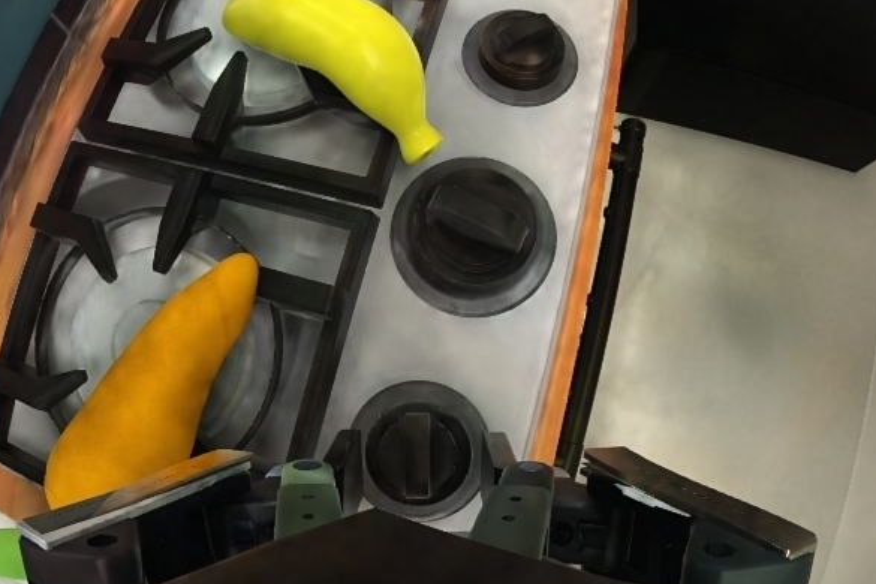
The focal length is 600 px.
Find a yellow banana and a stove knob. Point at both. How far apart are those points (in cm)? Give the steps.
Yellow banana: at (328, 24), depth ≈ 17.6 cm
Stove knob: at (412, 469), depth ≈ 17.6 cm
Difference across the image ≈ 14.1 cm
Depth difference = 17.6 - 17.6 = 0.0 cm
Total distance = √(difference across the image² + depth difference²) = √(14.1² + 0.0²) = 14.1 cm
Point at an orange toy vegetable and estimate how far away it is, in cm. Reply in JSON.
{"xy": [171, 354], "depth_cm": 16.0}
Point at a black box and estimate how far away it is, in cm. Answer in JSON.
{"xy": [821, 77], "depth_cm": 67.8}
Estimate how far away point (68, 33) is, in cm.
25.5
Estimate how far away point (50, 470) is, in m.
0.15
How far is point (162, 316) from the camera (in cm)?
16.4
